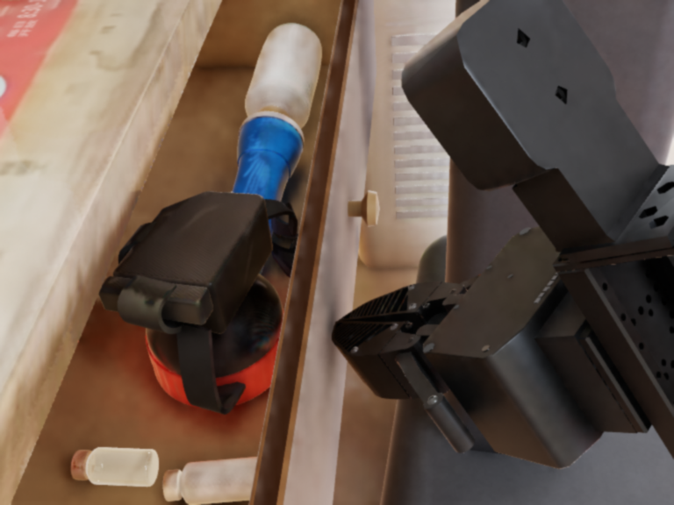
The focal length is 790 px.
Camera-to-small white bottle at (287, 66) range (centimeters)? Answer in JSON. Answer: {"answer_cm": 60.4}
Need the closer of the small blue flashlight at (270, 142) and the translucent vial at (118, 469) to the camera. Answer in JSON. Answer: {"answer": "translucent vial"}
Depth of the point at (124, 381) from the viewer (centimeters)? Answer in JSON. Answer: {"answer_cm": 45.8}
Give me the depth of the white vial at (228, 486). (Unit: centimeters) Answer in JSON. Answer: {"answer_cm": 38.4}
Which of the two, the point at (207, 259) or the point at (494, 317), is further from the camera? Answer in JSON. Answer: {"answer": "point at (207, 259)"}
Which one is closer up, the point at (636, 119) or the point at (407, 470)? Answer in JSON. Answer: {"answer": "point at (636, 119)"}
